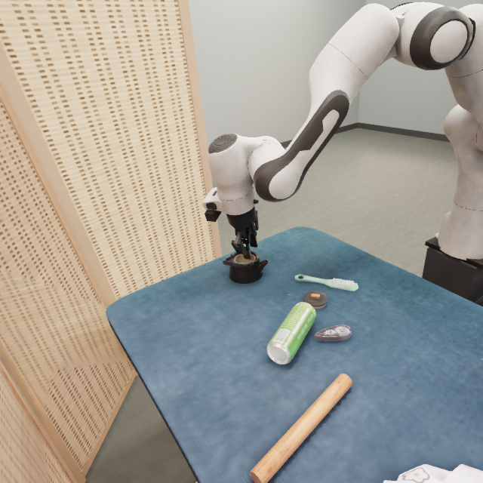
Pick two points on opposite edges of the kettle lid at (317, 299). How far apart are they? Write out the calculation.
Real size: about 5.7 cm
Edges: (303, 299), (327, 299)
Size in the image = 327 - 303 = 24 px
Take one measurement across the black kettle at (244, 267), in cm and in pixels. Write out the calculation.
Real size: about 10.5 cm
Edges: (228, 270), (266, 264)
Size in the image = sqrt((266 - 228)^2 + (270 - 264)^2) = 38 px
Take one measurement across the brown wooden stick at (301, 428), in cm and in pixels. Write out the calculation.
Real size: about 2.7 cm
Edges: (295, 423), (308, 435)
Size in the image = sqrt((308 - 295)^2 + (435 - 423)^2) = 18 px
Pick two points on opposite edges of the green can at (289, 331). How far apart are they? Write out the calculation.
Real size: about 5.3 cm
Edges: (280, 325), (303, 340)
Size in the image = sqrt((303 - 280)^2 + (340 - 325)^2) = 27 px
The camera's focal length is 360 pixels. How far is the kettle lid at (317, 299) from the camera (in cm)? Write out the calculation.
Depth = focal length * real size / size in the image = 360 * 5.7 / 24 = 85.5 cm
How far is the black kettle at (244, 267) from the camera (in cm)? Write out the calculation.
Depth = focal length * real size / size in the image = 360 * 10.5 / 38 = 99.5 cm
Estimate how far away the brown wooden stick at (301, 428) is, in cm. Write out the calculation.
Depth = focal length * real size / size in the image = 360 * 2.7 / 18 = 54.0 cm
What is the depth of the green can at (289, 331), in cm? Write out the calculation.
Depth = focal length * real size / size in the image = 360 * 5.3 / 27 = 70.7 cm
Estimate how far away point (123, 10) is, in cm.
116.4
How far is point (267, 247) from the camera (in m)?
1.15
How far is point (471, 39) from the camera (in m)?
0.66
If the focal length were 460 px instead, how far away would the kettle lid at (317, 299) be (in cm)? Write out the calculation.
Depth = focal length * real size / size in the image = 460 * 5.7 / 24 = 109.2 cm
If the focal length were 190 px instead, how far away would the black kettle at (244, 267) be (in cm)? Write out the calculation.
Depth = focal length * real size / size in the image = 190 * 10.5 / 38 = 52.5 cm
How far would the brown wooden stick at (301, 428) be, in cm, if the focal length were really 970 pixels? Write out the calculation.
Depth = focal length * real size / size in the image = 970 * 2.7 / 18 = 145.5 cm
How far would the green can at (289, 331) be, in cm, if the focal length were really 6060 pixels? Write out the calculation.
Depth = focal length * real size / size in the image = 6060 * 5.3 / 27 = 1189.6 cm
